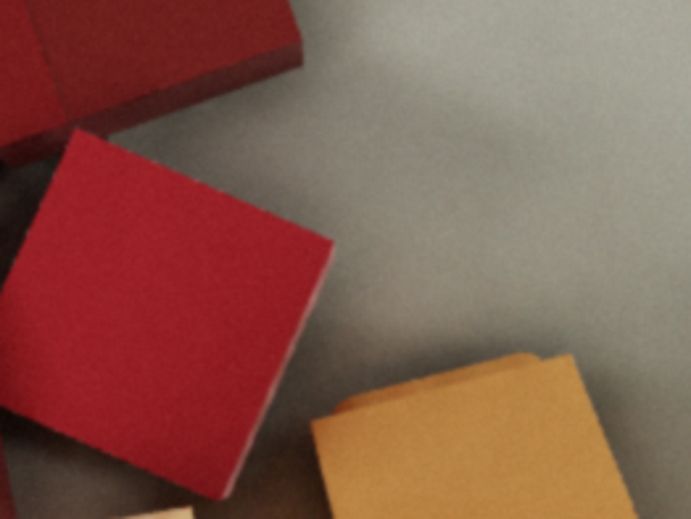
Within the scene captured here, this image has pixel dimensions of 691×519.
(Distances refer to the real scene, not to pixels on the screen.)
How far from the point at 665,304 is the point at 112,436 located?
0.072 m

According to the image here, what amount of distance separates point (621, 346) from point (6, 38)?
83 mm

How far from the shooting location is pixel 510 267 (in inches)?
8.95

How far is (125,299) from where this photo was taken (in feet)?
0.664

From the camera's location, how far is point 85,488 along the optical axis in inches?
8.82

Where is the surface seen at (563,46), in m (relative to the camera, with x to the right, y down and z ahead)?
(0.027, -0.027, 0.230)

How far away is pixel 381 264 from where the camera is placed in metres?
0.227

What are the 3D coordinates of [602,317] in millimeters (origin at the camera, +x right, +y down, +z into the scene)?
(32, 7, 227)

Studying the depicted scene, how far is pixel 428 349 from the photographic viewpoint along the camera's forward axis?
0.742 feet

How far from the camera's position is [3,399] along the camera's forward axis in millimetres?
201

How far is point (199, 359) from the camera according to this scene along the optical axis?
0.202 m

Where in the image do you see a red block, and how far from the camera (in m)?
(101, 11), 0.213 m

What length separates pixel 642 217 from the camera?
0.228 meters

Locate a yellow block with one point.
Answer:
(462,488)
